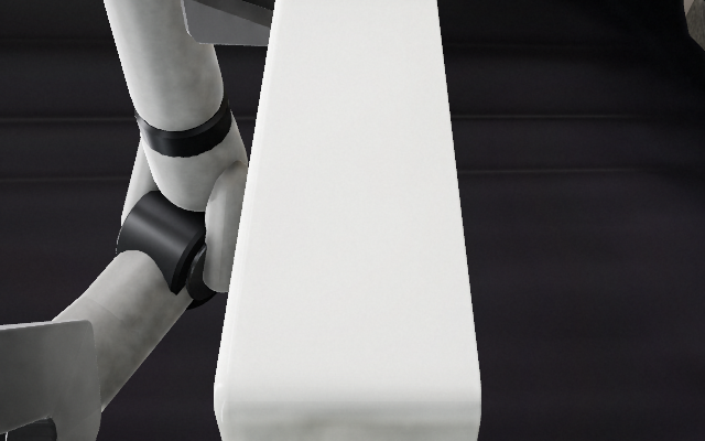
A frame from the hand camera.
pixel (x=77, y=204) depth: 58.6 in
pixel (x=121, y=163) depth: 61.5 in
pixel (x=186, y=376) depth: 56.0 in
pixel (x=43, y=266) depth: 58.4 in
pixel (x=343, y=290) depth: 3.1 in
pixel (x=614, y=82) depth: 64.0 in
